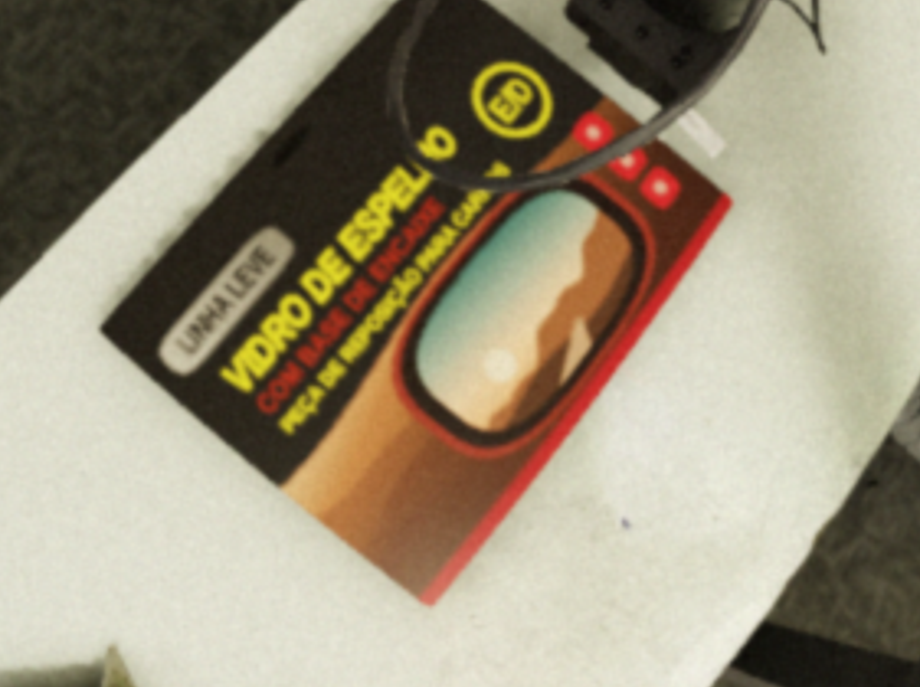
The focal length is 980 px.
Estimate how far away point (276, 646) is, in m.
0.405
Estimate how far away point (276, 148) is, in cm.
44.3
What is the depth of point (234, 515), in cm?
41.8
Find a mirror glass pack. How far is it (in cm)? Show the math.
Location: (404, 420)
Edge pixels: (260, 147), (587, 408)
Size in pixels = sqrt((587 - 260)^2 + (408 - 147)^2) = 418 px
True size: about 18.9 cm
Distance = focal length * true size / size in pixels = 980 * 18.9 / 418 = 44.3 cm
